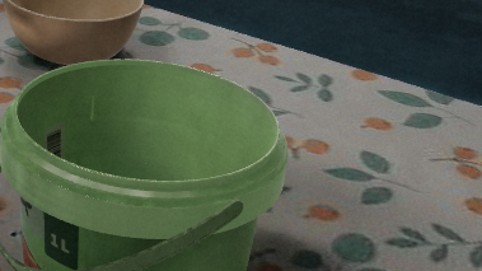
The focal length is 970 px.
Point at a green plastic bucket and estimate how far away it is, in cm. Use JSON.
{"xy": [169, 237], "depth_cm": 44.8}
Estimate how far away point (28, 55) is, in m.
0.824
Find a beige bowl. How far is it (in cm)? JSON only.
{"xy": [68, 13], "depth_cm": 86.7}
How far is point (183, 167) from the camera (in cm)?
57.9
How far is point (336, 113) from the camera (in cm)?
81.4
